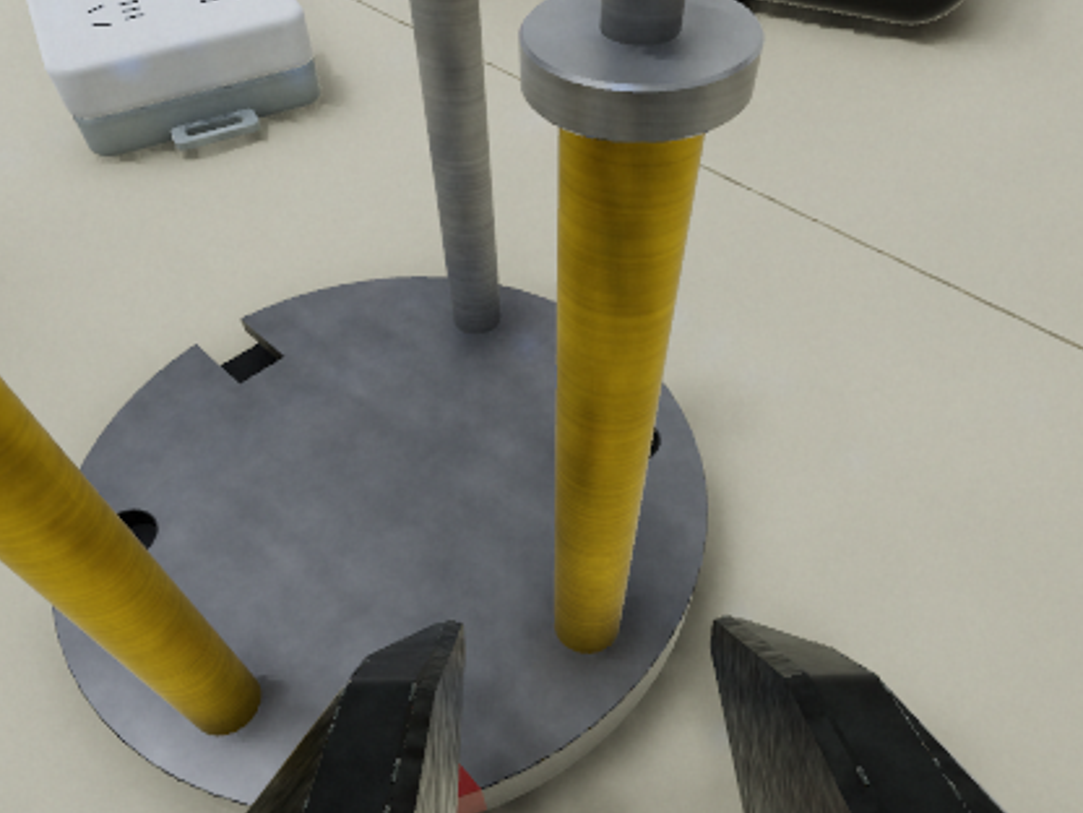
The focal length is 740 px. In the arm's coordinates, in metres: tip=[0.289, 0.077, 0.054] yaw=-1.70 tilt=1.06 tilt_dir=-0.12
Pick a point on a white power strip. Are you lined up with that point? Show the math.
White power strip: pixel (118, 58)
Spot straight below the gripper: (581, 702)
Error right in the image ≈ -0.139 m
Error up in the image ≈ 0.211 m
Image right, in the arm's axes = (cos(yaw), sin(yaw)) = (cos(-1.70), sin(-1.70)) = (-0.129, -0.992)
Image up, in the arm's axes = (-sin(yaw), cos(yaw)) = (0.992, -0.129)
Move = error right × image right + error up × image up = -0.139 × (-0.129, -0.992) + 0.211 × (0.992, -0.129) = (0.227, 0.111) m
New position = tip + move = (0.289, 0.077) + (0.227, 0.111) = (0.516, 0.188) m
Distance to move = √(0.227² + 0.111²) = 0.253 m
Lined up (within 0.02 m)? 0.253 ≥ 0.02, so no
